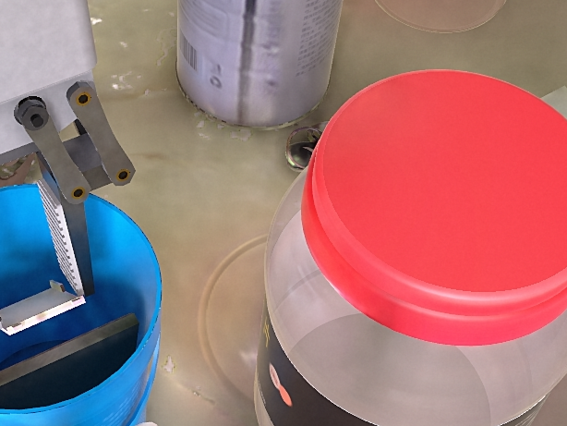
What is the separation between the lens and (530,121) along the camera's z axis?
45.6 centimetres

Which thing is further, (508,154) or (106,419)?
(106,419)

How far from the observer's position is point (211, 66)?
2.188 feet

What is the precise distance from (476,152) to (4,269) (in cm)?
24.0

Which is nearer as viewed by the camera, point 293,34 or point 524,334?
point 524,334

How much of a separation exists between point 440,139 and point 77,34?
0.15 metres

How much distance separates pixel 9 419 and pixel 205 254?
21.8 centimetres

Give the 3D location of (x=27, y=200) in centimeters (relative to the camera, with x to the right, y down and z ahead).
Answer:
(-11.9, -0.6, 51.3)

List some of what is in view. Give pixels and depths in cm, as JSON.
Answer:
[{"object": "grey canister", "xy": [267, 42], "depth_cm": 64.0}, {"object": "large clear jar", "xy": [512, 188], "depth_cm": 43.5}, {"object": "small flat square slab", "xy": [14, 317], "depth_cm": 49.8}]

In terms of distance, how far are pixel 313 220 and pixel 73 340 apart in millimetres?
127

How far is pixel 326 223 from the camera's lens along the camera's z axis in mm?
425

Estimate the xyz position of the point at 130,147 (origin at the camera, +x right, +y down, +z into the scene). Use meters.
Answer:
(-0.094, -0.040, 0.686)

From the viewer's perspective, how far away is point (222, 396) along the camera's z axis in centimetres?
59.2

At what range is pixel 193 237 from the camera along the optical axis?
0.65m

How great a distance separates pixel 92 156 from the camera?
0.46 m

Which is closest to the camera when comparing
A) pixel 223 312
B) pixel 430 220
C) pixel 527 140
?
pixel 430 220

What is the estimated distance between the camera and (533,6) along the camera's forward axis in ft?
2.59

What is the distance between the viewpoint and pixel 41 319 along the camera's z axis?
48.0 centimetres
